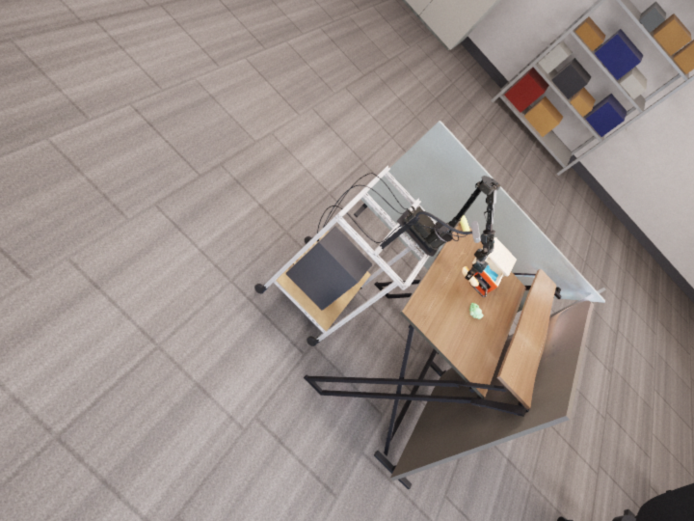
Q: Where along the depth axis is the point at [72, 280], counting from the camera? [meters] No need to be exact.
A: around 2.2 m
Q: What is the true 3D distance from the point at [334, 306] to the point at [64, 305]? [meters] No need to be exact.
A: around 1.2 m
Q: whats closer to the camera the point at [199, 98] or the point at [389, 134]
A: the point at [199, 98]
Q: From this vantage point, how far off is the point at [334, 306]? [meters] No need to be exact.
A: around 2.7 m
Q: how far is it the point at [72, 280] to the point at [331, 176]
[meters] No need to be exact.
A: around 1.7 m
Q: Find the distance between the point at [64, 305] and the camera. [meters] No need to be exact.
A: around 2.1 m
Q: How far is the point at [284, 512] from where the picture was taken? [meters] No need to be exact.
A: around 2.2 m
